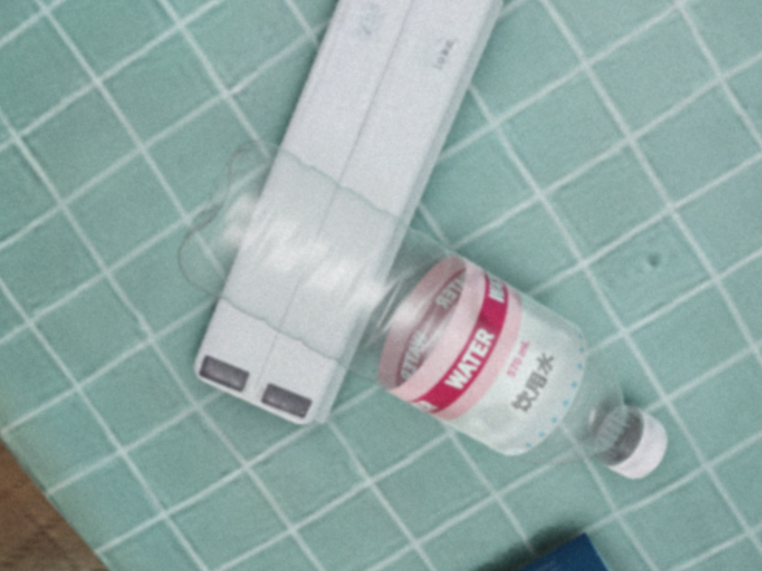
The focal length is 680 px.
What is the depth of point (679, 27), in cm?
30.6
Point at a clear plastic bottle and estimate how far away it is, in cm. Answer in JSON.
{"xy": [330, 263], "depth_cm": 24.4}
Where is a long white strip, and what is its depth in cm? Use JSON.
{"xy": [426, 28], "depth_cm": 29.8}
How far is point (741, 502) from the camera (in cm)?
32.7
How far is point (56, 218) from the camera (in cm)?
33.5
